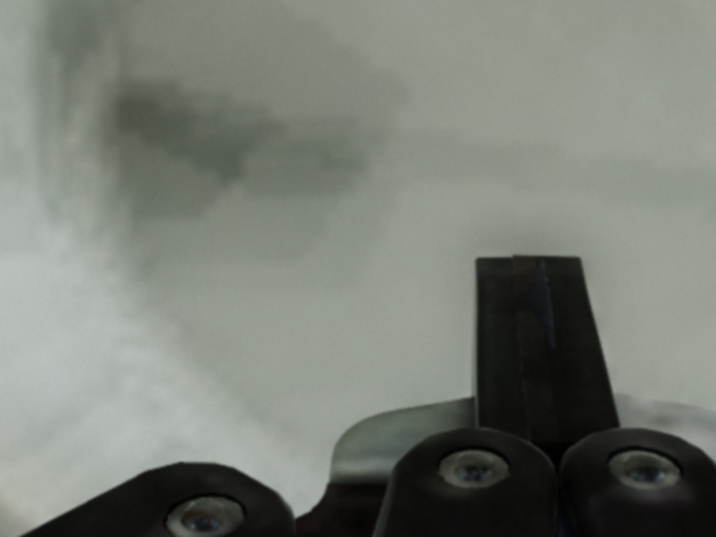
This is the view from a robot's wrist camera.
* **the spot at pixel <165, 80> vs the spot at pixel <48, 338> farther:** The spot at pixel <48, 338>
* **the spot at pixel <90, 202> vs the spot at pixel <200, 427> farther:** The spot at pixel <200, 427>
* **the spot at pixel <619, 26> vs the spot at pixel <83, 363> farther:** The spot at pixel <83, 363>
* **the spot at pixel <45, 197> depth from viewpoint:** 14.4 cm
